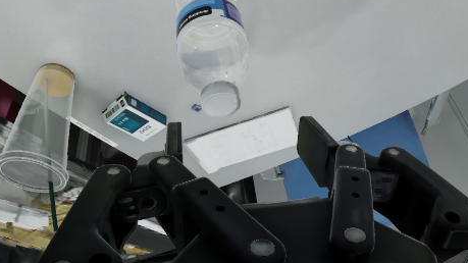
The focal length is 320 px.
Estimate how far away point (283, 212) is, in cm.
9.3
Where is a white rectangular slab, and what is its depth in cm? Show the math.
Position in the image: (266, 140)
Endpoints: (193, 157), (294, 124)
Size in pixels = sqrt((294 - 193)**2 + (157 - 124)**2) = 106 px
True size ~ 21.5 cm
Distance = focal length * true size / size in pixels = 320 * 21.5 / 106 = 64.9 cm
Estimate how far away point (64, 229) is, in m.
0.085
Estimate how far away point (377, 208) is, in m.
0.119
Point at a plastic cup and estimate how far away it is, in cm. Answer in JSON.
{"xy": [53, 116], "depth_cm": 39.3}
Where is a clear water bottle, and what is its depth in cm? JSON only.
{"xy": [208, 14], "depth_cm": 25.5}
